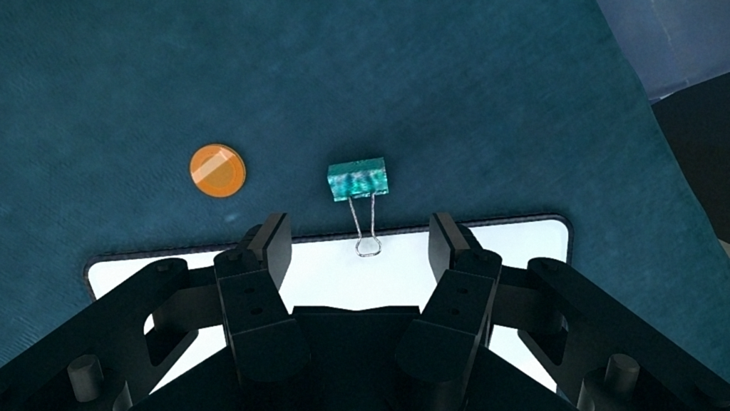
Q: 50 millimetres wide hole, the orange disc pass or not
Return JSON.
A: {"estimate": true}
